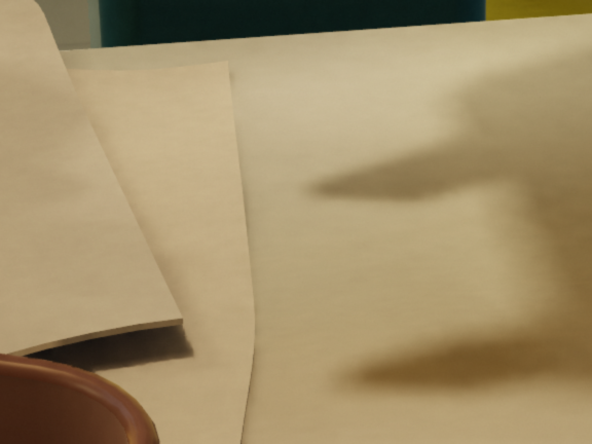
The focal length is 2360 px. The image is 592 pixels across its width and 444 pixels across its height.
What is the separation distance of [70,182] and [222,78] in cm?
7.3

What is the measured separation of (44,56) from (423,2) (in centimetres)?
33.9

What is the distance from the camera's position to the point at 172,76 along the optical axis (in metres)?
0.533

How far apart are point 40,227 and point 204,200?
0.121 ft

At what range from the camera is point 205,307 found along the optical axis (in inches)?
16.87

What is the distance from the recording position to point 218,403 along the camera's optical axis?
39.6 centimetres

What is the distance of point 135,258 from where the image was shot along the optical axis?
1.422 feet

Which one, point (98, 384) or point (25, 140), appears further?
point (25, 140)

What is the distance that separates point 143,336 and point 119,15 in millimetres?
434

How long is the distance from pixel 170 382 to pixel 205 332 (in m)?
0.019

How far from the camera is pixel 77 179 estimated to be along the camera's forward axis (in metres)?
0.469

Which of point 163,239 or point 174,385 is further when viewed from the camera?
point 163,239

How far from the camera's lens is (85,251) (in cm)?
43.7

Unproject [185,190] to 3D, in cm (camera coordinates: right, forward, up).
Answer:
(-2.2, 47.4, 0.6)

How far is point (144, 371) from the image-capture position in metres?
0.407

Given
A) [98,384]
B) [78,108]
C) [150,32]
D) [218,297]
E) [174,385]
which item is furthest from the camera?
[150,32]

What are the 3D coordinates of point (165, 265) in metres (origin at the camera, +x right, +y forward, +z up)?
(-0.024, 0.445, -0.008)

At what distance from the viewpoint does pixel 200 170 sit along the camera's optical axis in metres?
0.483

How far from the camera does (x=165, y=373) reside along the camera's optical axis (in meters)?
0.406

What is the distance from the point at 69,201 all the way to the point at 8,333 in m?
0.055

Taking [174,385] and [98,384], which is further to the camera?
[174,385]

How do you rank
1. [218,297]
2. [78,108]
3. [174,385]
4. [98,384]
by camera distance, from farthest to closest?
1. [78,108]
2. [218,297]
3. [174,385]
4. [98,384]

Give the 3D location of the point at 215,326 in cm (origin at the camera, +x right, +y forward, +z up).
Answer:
(-1.4, 42.2, -1.9)
